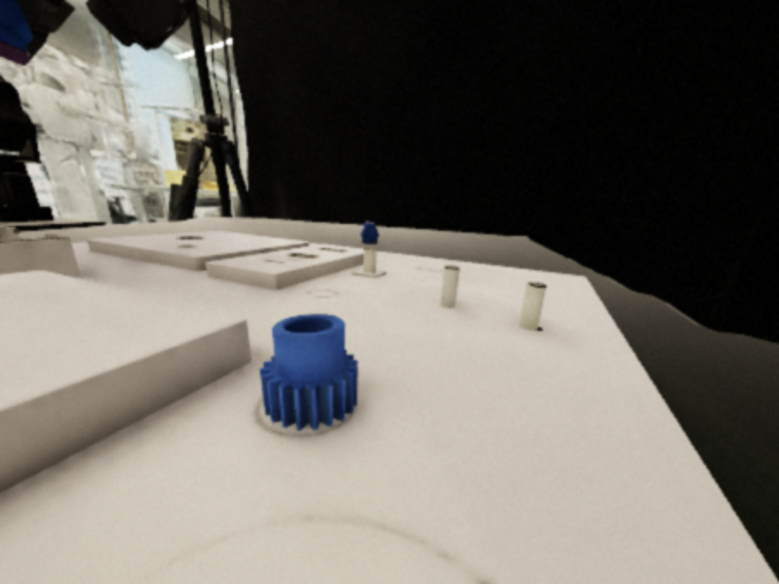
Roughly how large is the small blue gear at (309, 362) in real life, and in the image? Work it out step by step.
Actual span ≈ 2.5 cm
Endpoints: (309, 313), (309, 423)
Span in pixels = 423 − 313 = 110 px
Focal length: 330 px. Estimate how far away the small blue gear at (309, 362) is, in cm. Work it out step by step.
Distance from the camera = focal length × actual span / span in pixels = 330 × 2.5 / 110 = 7.5 cm
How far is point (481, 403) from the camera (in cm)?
8.4
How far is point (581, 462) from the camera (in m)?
0.067
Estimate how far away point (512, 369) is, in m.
0.103
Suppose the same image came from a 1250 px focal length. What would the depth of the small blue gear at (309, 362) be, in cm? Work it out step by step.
Distance from the camera = focal length × actual span / span in pixels = 1250 × 2.5 / 110 = 28.4 cm
